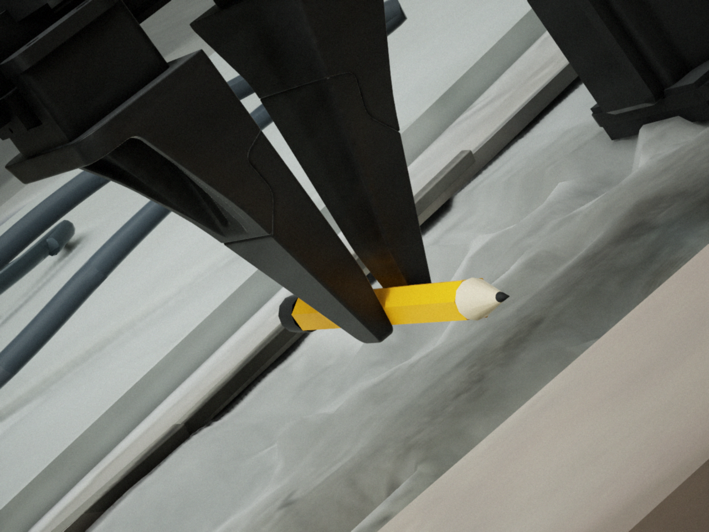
Of the yellow pencil seen at (430, 300) and the dark blue-grey cord seen at (57, 318), which is a longer way from the camera? dark blue-grey cord
Please verify whether the lens is less than 0.29 m from point (132, 62). no
Give the 3D distance separating the dark blue-grey cord seen at (57, 318) and the yellow pencil seen at (430, 300). Answer in metres. Roughly is fine. Digits only. 0.37
